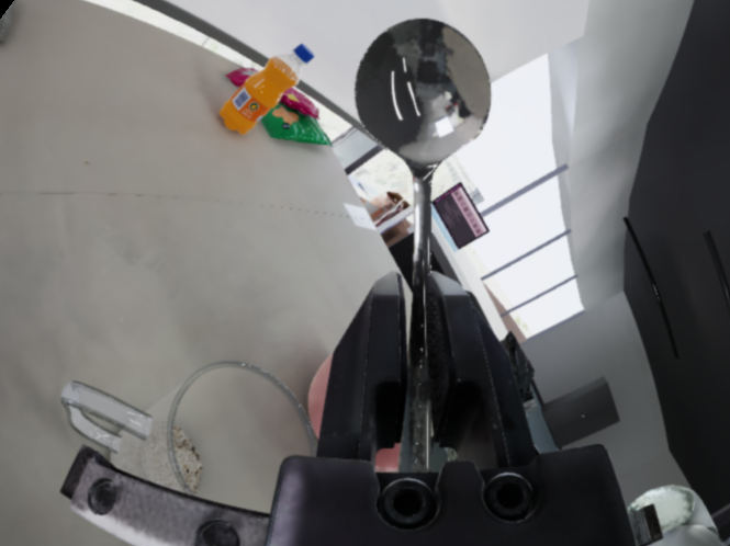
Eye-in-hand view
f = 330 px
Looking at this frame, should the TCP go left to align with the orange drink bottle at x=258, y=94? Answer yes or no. Yes
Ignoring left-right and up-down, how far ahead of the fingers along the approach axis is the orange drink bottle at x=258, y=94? 35.2cm
